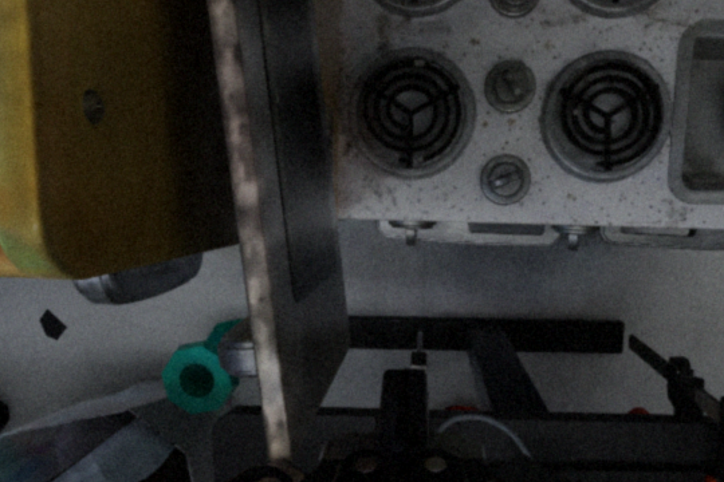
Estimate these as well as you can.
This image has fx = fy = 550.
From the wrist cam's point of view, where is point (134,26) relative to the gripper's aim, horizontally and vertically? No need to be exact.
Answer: left by 3in, up by 4in
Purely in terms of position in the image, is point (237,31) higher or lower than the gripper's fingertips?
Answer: higher
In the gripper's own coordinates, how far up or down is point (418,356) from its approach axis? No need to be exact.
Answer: down by 7in
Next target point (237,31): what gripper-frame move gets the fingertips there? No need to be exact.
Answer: left by 2in, up by 4in, forward by 2in
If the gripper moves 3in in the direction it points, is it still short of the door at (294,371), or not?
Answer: no
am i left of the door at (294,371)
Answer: no
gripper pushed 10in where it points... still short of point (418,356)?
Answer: yes
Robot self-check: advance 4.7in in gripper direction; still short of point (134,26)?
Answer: no
